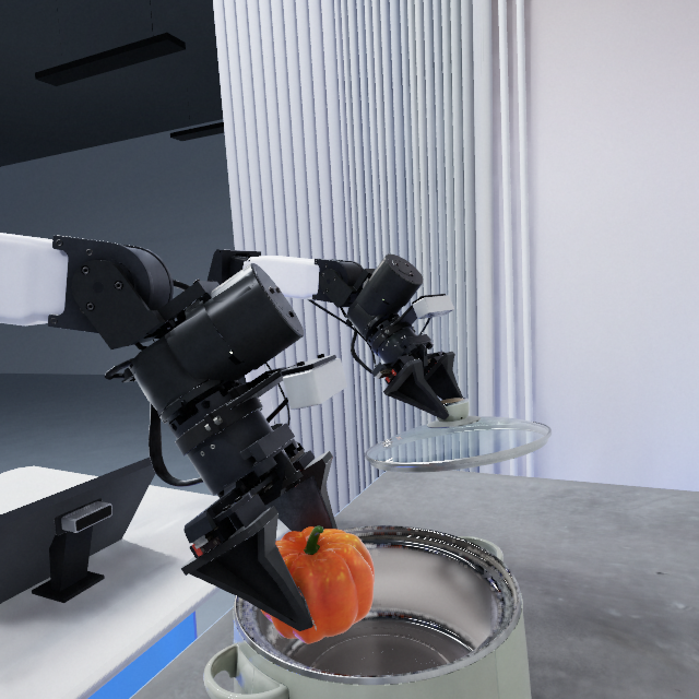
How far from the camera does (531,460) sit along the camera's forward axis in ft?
5.747

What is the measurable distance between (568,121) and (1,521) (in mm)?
1657

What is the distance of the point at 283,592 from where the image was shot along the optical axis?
0.333 meters

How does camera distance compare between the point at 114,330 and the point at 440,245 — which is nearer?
the point at 114,330

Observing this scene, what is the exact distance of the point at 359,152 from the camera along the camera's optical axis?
1858mm

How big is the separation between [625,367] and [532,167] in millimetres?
647

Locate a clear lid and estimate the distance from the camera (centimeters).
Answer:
[421,446], 66.0 centimeters

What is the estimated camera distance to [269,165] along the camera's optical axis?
200.4 centimetres

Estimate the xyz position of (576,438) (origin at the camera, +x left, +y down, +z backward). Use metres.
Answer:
(-0.688, 0.270, -1.710)

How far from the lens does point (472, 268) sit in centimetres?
175.3

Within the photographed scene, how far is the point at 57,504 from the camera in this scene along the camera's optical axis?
2.236 feet

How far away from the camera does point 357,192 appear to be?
1878 millimetres

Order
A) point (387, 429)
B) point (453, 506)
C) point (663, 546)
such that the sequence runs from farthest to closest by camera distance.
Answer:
point (387, 429), point (453, 506), point (663, 546)

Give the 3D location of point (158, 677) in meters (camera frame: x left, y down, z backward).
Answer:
(0.196, 0.337, -0.577)

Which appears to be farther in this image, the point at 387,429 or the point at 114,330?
the point at 387,429

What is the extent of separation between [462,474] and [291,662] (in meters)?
0.821

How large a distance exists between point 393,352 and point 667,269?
118.7cm

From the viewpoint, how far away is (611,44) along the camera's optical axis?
5.106 feet
